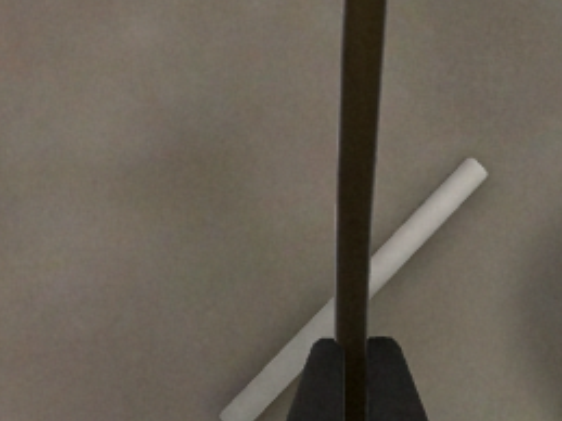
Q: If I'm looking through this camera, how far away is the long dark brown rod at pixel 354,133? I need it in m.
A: about 0.09 metres
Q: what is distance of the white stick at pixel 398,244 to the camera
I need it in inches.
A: about 11 inches
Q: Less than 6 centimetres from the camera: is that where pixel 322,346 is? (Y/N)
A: N
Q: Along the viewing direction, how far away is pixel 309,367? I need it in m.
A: about 0.11 metres
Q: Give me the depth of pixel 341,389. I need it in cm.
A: about 10 centimetres
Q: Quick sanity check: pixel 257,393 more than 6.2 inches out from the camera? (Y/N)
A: Y
